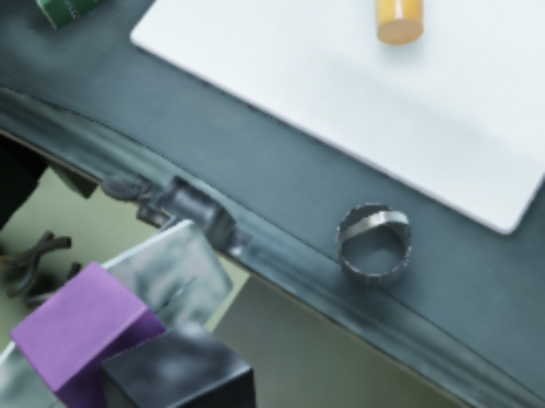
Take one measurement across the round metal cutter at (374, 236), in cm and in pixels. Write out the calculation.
Actual span ≈ 6.3 cm
Opposite edges: (374, 203), (374, 288)
Span in pixels = 288 − 203 = 85 px
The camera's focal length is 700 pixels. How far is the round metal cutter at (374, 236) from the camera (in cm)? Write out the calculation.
Depth = focal length × actual span / span in pixels = 700 × 6.3 / 85 = 51.9 cm
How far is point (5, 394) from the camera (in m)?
0.27
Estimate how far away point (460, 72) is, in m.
0.56
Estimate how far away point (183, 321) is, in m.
0.30
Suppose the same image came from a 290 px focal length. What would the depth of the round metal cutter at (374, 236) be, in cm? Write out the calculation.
Depth = focal length × actual span / span in pixels = 290 × 6.3 / 85 = 21.5 cm
